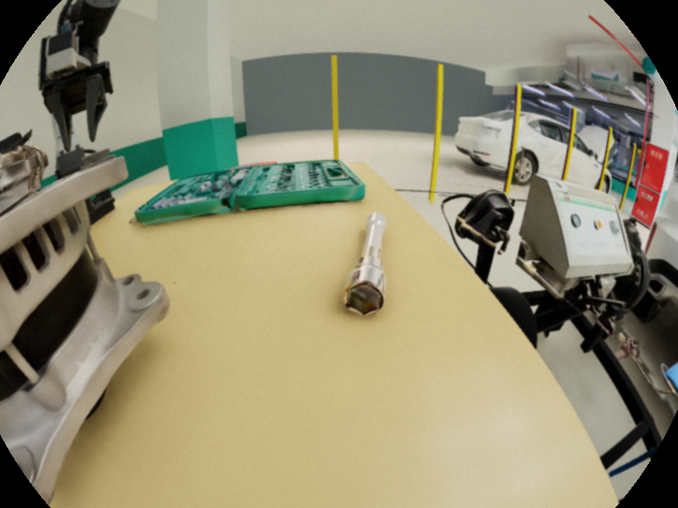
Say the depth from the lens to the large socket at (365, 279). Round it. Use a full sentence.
The large socket at (365, 279) has a depth from the camera of 17 centimeters.
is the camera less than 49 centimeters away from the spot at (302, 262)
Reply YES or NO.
YES
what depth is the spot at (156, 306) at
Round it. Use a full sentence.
Relative to the camera, the spot at (156, 306) sits at a depth of 12 centimeters.
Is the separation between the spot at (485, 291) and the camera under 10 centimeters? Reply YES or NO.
NO
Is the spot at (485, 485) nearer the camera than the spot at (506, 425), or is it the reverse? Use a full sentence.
Looking at the spot at (485, 485) and the spot at (506, 425), what sits nearer the lens is the spot at (485, 485).
